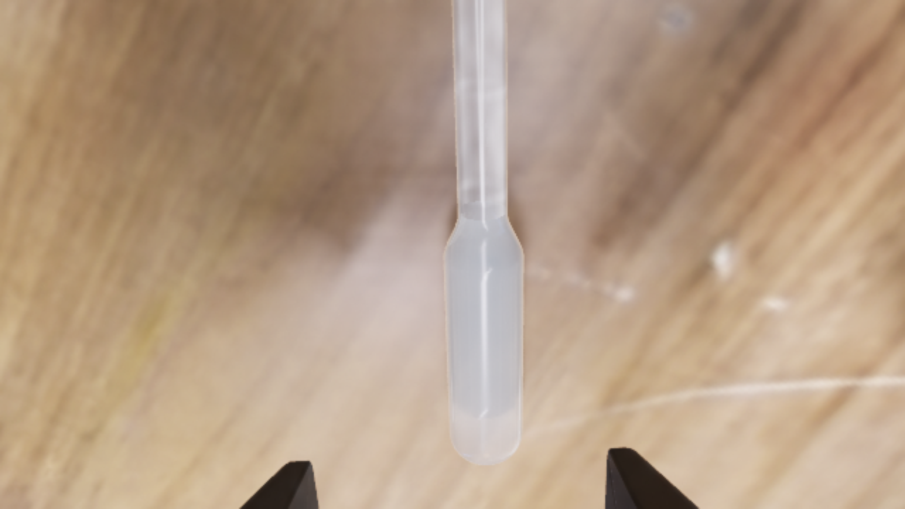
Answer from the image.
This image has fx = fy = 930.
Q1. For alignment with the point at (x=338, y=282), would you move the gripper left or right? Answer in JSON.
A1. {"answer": "left"}

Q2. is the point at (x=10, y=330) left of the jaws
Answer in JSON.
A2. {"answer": true}

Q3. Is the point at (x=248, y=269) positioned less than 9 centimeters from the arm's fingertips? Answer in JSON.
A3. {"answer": true}

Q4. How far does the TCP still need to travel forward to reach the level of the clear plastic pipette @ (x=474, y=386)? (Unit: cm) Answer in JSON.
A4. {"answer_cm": 3}

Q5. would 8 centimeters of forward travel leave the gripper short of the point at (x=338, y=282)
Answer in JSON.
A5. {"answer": false}

